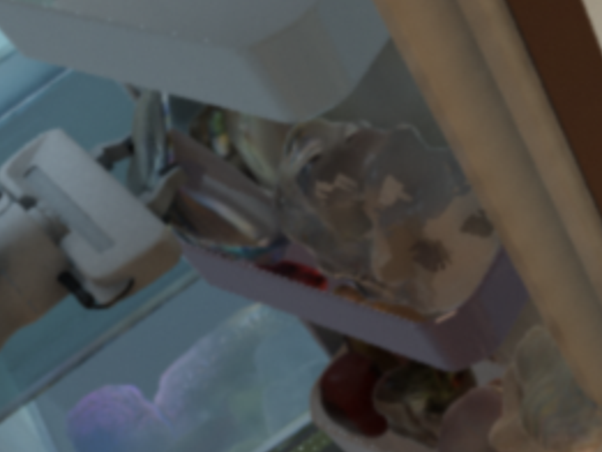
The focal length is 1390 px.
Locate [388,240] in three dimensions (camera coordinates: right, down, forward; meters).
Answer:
(0.070, 0.012, 1.111)

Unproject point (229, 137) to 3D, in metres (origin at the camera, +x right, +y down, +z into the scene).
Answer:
(-0.067, -0.083, 1.308)

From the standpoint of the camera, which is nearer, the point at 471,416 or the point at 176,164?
the point at 176,164

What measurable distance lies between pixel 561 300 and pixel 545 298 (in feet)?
0.069

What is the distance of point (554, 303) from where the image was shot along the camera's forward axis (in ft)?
3.801

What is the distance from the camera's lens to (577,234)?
109.4 centimetres

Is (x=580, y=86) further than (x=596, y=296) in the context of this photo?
No

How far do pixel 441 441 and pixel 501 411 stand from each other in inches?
2.87

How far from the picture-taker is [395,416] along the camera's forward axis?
1.521 metres

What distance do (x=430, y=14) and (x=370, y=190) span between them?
0.212 m

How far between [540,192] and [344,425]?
570 millimetres

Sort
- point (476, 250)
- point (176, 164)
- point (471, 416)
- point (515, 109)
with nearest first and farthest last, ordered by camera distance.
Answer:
point (515, 109) < point (476, 250) < point (176, 164) < point (471, 416)

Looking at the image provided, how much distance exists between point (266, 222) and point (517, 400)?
1.051 ft

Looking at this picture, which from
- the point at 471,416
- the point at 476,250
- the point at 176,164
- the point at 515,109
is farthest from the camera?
the point at 471,416

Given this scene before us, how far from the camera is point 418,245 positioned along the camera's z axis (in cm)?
111.2

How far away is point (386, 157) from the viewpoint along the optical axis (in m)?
1.116

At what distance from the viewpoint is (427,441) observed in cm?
152.3

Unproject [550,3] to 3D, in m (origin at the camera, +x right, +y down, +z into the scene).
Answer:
(0.173, -0.155, 0.959)

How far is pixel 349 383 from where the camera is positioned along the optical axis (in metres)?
1.536

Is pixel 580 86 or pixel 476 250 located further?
pixel 476 250

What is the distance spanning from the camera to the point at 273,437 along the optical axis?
188.2cm

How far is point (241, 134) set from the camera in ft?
4.214

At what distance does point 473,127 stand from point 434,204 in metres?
0.092
